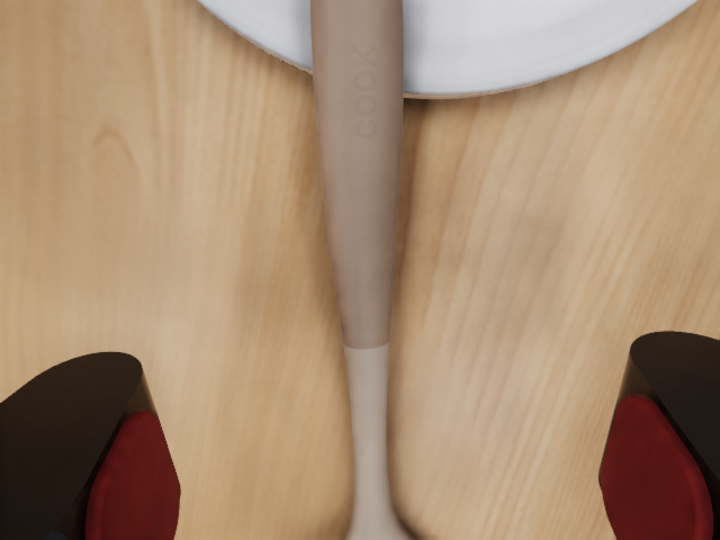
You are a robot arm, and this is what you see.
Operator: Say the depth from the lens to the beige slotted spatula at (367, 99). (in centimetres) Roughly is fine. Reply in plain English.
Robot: From the lens, the beige slotted spatula at (367, 99) is about 11 centimetres away.
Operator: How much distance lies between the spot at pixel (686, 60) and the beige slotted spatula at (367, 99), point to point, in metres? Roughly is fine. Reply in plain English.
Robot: Going straight from the spot at pixel (686, 60) to the beige slotted spatula at (367, 99) covers 0.10 metres.
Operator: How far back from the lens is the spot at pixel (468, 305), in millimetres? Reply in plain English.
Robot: The spot at pixel (468, 305) appears at a camera distance of 157 millimetres.
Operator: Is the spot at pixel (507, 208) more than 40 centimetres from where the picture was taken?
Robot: No.
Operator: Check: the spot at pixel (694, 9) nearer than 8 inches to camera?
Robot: Yes.
